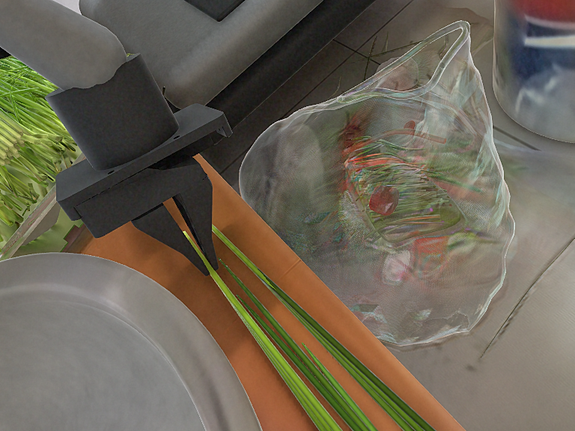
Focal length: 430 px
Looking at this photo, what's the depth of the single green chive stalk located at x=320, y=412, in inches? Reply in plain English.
Estimated at 9.5 inches.

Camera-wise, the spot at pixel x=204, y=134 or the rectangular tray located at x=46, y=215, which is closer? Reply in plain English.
The spot at pixel x=204, y=134 is in front.

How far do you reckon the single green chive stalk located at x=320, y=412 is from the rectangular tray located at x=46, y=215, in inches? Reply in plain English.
Close to 11.3 inches.

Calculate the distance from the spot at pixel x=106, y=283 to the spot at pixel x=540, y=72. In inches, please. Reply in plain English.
About 21.6 inches.

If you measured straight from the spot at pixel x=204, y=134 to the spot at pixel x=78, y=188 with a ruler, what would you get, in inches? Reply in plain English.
approx 2.9 inches

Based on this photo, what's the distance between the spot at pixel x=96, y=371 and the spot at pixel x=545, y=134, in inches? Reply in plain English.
Somewhere around 24.8 inches.

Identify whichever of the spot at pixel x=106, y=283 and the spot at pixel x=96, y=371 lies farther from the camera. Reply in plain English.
The spot at pixel x=96, y=371 is the farther one.

